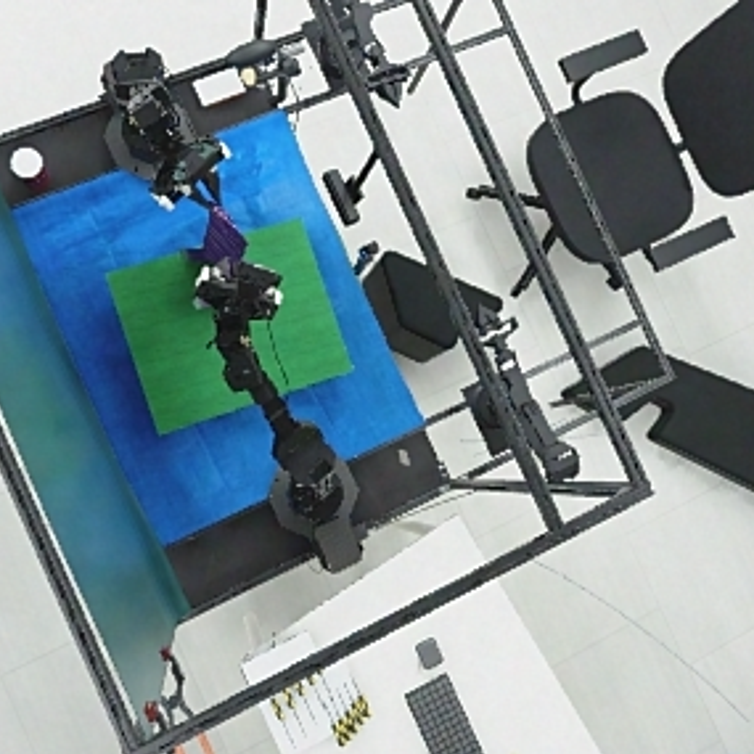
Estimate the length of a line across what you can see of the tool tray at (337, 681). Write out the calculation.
True span ≈ 21.7 cm
Opposite edges: (273, 735), (357, 693)
Apparent span = √((357 − 273)² + (735 − 693)²) = 94 px
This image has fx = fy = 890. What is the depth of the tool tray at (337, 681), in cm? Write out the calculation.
Depth = focal length × true span / apparent span = 890 × 21.7 / 94 = 205.5 cm
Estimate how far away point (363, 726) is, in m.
2.15
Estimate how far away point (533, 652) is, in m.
2.25
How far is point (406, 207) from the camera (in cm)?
121.5
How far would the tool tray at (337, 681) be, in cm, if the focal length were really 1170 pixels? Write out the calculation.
Depth = focal length × true span / apparent span = 1170 × 21.7 / 94 = 270.1 cm
